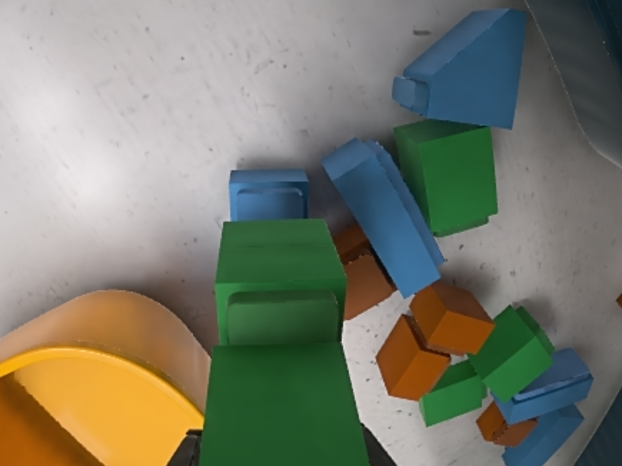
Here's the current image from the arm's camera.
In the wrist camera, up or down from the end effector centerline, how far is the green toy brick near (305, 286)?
up 30mm
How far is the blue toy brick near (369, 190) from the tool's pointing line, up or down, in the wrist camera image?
up 31mm
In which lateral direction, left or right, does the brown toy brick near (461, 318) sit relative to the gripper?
right
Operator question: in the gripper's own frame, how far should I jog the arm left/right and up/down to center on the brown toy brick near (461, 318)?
right 90mm, then down 29mm
